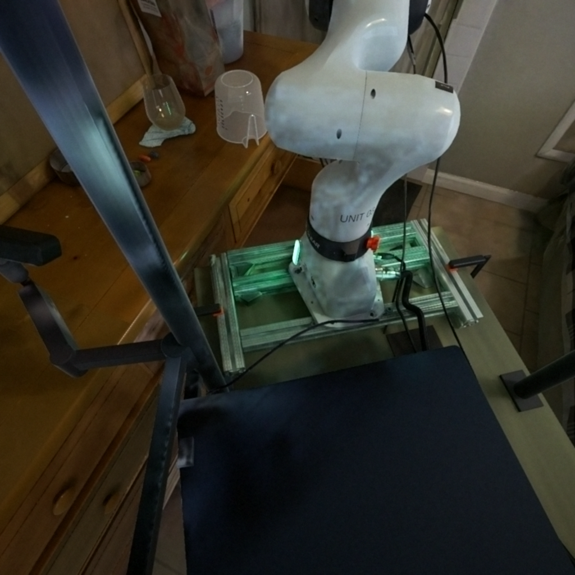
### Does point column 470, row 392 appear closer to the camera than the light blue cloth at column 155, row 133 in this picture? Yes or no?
Yes.

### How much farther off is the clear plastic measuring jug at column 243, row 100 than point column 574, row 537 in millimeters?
Roughly 263mm.

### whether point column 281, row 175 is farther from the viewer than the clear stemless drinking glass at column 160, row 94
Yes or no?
Yes.

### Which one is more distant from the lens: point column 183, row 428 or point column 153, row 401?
Point column 153, row 401.

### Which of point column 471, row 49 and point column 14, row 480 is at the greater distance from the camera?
Point column 471, row 49.

